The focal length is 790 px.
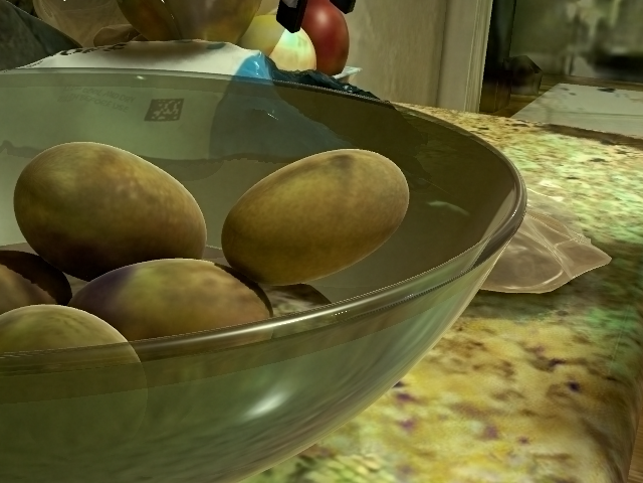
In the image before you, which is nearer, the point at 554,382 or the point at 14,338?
the point at 14,338

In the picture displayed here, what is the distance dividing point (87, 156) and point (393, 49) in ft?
5.303

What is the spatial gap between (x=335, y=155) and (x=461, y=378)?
0.109m

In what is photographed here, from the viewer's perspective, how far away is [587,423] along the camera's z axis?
30.3 centimetres

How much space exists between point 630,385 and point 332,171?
0.533 ft

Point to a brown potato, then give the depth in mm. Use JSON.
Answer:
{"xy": [309, 240], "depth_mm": 280}

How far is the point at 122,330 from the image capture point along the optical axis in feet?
0.887

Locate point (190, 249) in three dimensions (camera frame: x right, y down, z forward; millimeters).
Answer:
(-54, 3, 323)

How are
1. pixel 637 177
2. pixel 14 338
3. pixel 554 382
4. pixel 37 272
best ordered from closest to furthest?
pixel 14 338 < pixel 37 272 < pixel 554 382 < pixel 637 177

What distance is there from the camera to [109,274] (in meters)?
0.289

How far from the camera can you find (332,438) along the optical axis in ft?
0.933

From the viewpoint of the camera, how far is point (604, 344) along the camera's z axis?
1.200 ft

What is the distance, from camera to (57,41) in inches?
27.59

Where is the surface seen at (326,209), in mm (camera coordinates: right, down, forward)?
(2, -11, 280)

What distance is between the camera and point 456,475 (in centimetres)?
26.8

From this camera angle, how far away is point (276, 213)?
28.1 cm

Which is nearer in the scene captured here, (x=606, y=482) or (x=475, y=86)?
(x=606, y=482)

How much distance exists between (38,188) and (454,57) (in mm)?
1983
